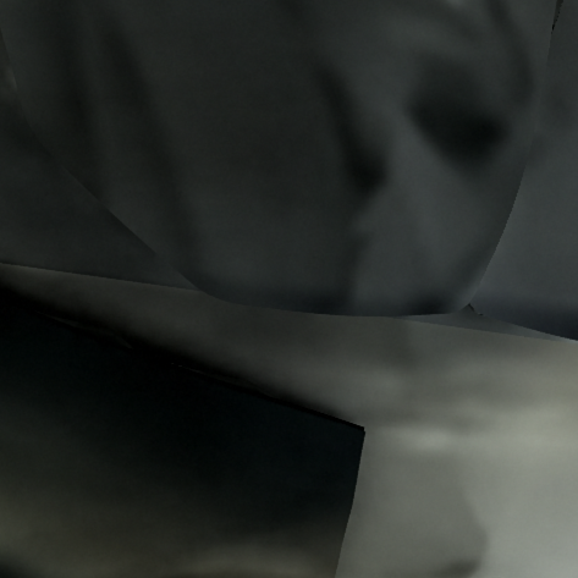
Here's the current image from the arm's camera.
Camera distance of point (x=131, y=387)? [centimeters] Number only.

6.9

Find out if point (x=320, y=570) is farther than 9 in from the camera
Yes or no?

no

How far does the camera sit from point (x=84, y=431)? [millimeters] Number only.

71

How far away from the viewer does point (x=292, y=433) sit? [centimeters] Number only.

7.5

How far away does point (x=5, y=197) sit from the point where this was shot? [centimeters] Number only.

6.5

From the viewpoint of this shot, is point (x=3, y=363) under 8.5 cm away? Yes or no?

yes

